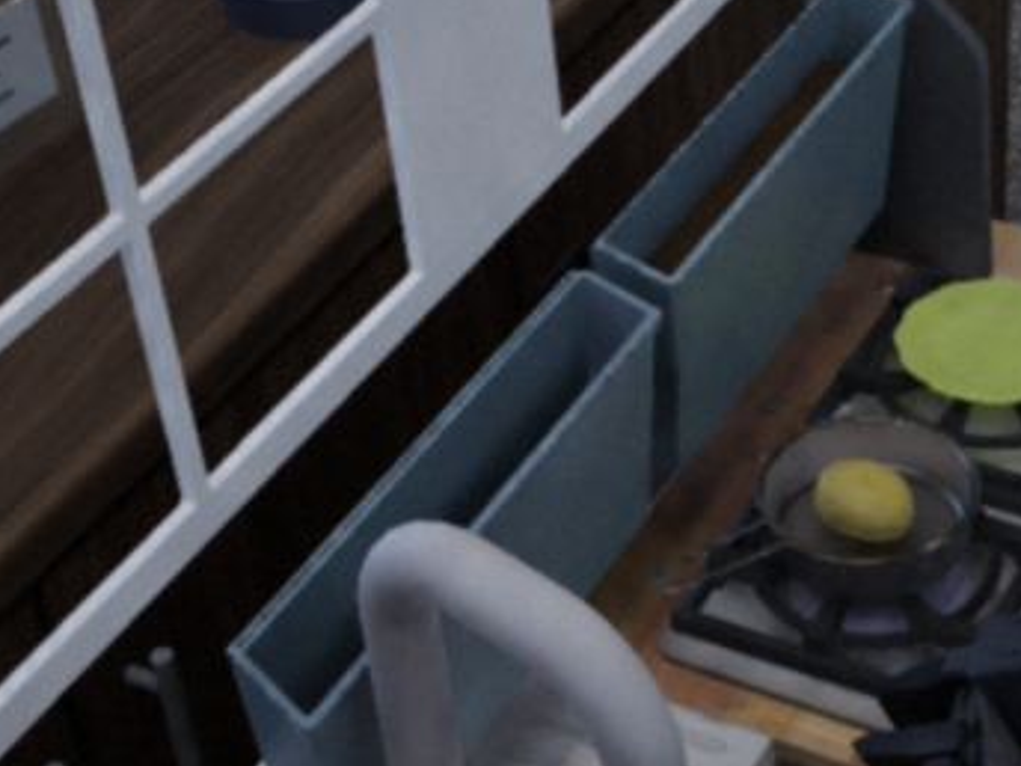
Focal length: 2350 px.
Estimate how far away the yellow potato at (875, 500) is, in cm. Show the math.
True span ~ 4.2 cm
Edges: (813, 500), (910, 500)
Apparent span = 910 - 813 = 97 px
Depth = focal length * true span / apparent span = 2350 * 4.2 / 97 = 101.8 cm
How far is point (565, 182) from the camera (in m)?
1.27
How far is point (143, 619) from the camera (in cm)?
101.0
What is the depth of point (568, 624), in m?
0.70
